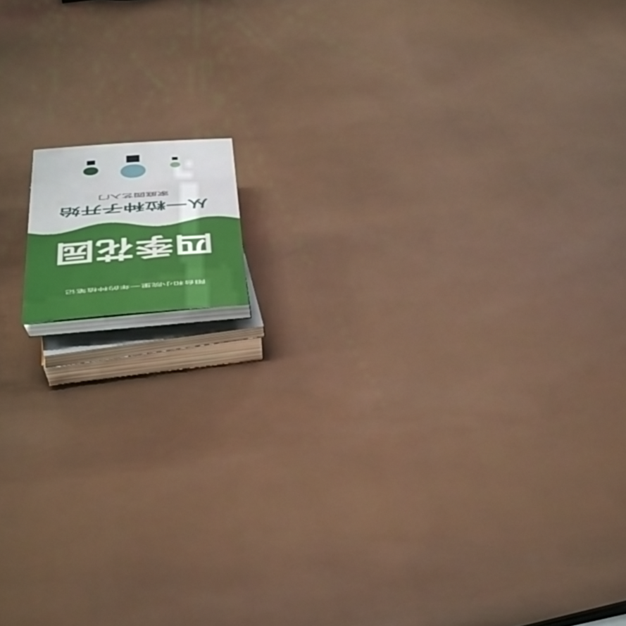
In this image, the depth of the spot at (448, 174) is roughly 49.6 inches.
From the lens, the spot at (3, 422) is about 40.0 inches away.
Along the camera's viewing axis, the spot at (411, 368) is 41.5 inches out.
Looking at the spot at (62, 413) and the spot at (410, 41), the one further back is the spot at (410, 41).
The distance between the lens and the spot at (98, 416) is 40.1 inches.
Seen from the camera, the spot at (360, 279) lies at a depth of 44.9 inches.
